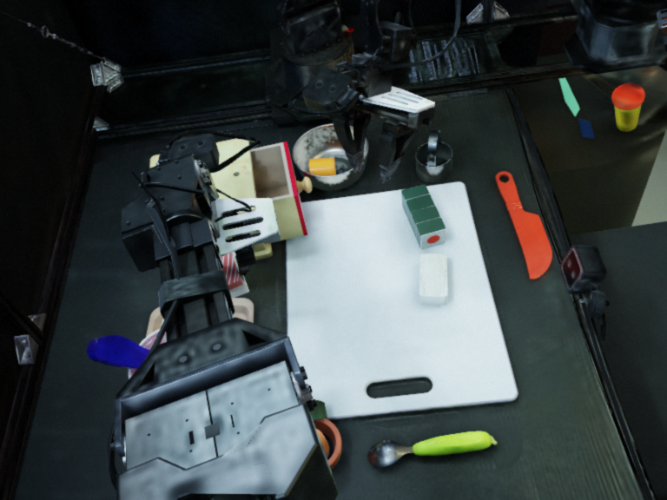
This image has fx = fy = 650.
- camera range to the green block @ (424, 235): 89 cm.
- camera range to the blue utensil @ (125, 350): 72 cm.
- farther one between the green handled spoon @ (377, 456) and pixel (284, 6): Pixel (284, 6).
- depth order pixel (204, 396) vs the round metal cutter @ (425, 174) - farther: The round metal cutter @ (425, 174).
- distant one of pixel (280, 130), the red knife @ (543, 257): Pixel (280, 130).
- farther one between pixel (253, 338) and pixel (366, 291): Pixel (366, 291).
